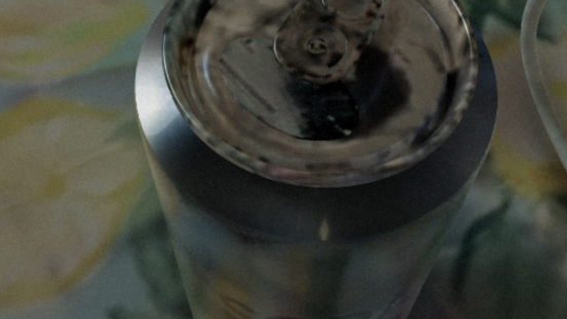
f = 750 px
Estimate depth: the soda can located at <314, 184>. Report lengths in cm. Answer: 11.4 cm
What depth does the camera see pixel <423, 88> at (cm)? Answer: 12.5 cm
Which is the more faraway one, pixel <325, 109> or pixel <155, 251>? Answer: pixel <155, 251>
How far away does pixel <287, 317> sit from the point where this was shot (cm)? Answer: 15.1 cm
Pixel <528, 65> is how far from the soda can located at <314, 184> (cm)? Answer: 14.0 cm
depth of pixel <564, 96>
Report lengths in cm. Answer: 26.8 cm
Camera distance of pixel <505, 129> (cm)? Answer: 26.1 cm
